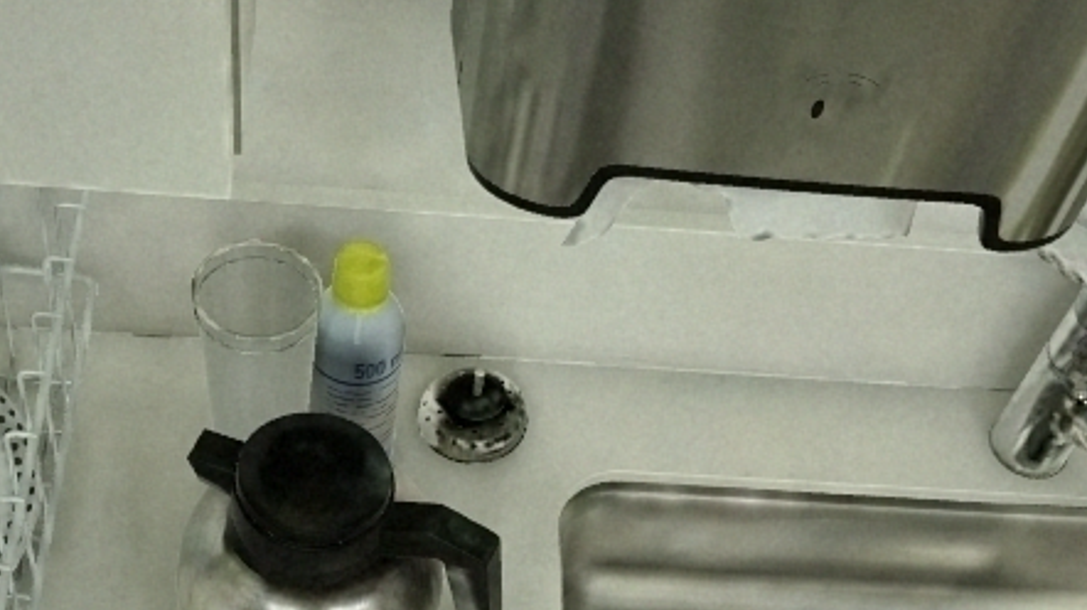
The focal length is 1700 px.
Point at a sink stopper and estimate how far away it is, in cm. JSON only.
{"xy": [473, 402], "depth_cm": 121.8}
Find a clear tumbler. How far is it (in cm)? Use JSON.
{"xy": [274, 360], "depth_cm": 104.5}
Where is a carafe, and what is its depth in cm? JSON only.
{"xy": [357, 596], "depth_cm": 101.0}
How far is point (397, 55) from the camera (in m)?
1.060
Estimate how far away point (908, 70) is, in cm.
79.9
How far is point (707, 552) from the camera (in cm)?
130.3
